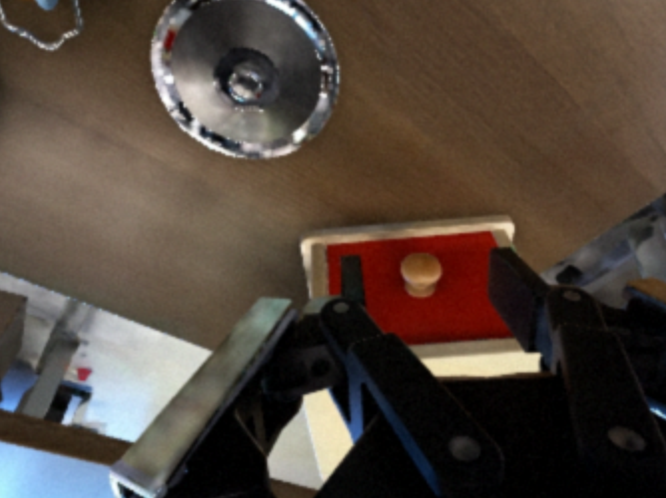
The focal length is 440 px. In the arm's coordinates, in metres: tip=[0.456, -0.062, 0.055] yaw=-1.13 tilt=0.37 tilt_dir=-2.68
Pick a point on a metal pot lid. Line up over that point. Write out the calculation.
Metal pot lid: at (278, 56)
Where the gripper would land: (386, 126)
Offset right in the picture ≈ -0.058 m
Offset up in the picture ≈ 0.045 m
Picture right, in the arm's axes = (cos(yaw), sin(yaw)) = (cos(-1.13), sin(-1.13)) = (0.427, -0.904)
Picture up, in the arm's axes = (-sin(yaw), cos(yaw)) = (0.904, 0.427)
Move = offset right × picture right + offset up × picture up = -0.058 × (0.427, -0.904) + 0.045 × (0.904, 0.427) = (0.016, 0.072) m
Target = tip + move = (0.456, -0.062) + (0.016, 0.072) = (0.472, 0.010) m
Distance to move = √(0.016² + 0.072²) = 0.074 m
Lined up already (within 0.02 m)? 0.074 ≥ 0.02, so no
